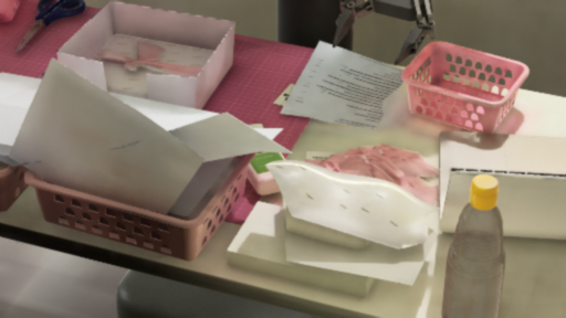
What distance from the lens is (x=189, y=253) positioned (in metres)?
1.586

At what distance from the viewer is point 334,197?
61.47 inches

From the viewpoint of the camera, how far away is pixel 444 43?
1.910m

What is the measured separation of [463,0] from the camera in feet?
8.014

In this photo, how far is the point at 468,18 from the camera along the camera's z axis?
8.071 ft

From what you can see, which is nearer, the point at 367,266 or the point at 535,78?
the point at 367,266

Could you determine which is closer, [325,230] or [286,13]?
[325,230]

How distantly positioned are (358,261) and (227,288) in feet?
0.572

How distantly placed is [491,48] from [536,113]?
2.036 ft

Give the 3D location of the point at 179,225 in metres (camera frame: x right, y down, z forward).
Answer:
(-0.124, 0.080, 1.544)

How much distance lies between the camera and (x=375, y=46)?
2.575 metres

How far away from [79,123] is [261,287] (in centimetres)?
29.6

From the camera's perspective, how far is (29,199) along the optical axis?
1.705 metres

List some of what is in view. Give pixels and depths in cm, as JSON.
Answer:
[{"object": "long pink basket", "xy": [192, 240], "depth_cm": 157.2}, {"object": "small pink basket", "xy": [451, 99], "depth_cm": 190.0}, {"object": "white printed sheet", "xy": [328, 96], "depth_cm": 189.6}, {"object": "bottle", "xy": [465, 258], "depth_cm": 143.1}]

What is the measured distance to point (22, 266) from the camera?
2744 millimetres

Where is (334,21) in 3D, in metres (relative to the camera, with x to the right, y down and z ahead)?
(0.084, -0.224, 2.099)

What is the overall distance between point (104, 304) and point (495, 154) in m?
1.136

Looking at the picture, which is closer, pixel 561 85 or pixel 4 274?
pixel 561 85
